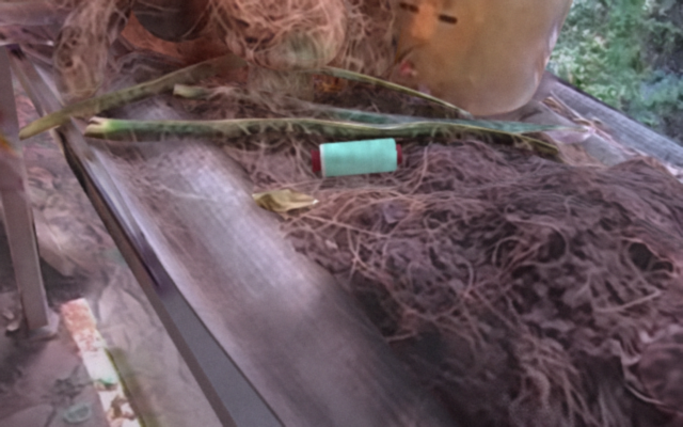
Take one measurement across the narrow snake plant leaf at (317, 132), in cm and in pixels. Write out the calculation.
Physical span ≈ 28.3 cm
Edges: (86, 126), (535, 139)
Apparent span = √((535 - 86)² + (139 - 126)²) = 449 px
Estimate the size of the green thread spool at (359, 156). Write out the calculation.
Physical span ≈ 5.4 cm
Edges: (311, 161), (402, 153)
Apparent span = √((402 - 311)² + (161 - 153)²) = 91 px
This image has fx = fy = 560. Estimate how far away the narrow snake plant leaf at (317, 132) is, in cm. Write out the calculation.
Distance from the camera = focal length · physical span / apparent span = 560 · 28.3 / 449 = 35.3 cm
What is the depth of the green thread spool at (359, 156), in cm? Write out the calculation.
Distance from the camera = focal length · physical span / apparent span = 560 · 5.4 / 91 = 33.2 cm
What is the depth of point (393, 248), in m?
0.281
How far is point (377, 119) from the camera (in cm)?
38.9
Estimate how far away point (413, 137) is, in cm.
37.2
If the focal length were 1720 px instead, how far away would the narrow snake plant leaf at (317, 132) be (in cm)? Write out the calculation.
Distance from the camera = focal length · physical span / apparent span = 1720 · 28.3 / 449 = 108.4 cm
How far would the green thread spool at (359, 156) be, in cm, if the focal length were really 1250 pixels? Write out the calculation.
Distance from the camera = focal length · physical span / apparent span = 1250 · 5.4 / 91 = 74.2 cm
